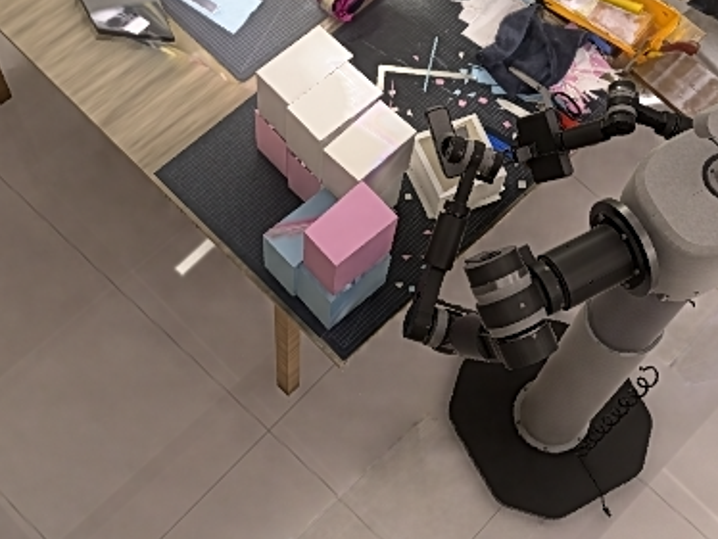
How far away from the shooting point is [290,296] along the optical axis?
8.184 feet

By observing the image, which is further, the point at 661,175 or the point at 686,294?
the point at 686,294

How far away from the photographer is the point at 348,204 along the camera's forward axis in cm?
222.7

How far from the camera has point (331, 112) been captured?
7.554 ft

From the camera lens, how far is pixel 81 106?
2646mm

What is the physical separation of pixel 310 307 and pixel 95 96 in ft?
2.321

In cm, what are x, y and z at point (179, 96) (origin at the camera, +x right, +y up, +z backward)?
(-40.9, 39.4, -266.8)

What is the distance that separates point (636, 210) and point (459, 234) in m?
0.429

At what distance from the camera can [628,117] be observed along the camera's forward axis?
2303 mm

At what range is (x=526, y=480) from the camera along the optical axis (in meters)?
3.156

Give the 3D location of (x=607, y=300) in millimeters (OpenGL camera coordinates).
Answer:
(502, -62, -2346)

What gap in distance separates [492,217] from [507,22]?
1.643 ft

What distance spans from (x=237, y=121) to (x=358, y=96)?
0.429m

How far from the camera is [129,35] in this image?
271.0 cm

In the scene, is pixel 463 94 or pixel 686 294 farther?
pixel 463 94

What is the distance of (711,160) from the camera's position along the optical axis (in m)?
1.902

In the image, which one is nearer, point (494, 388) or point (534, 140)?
point (534, 140)
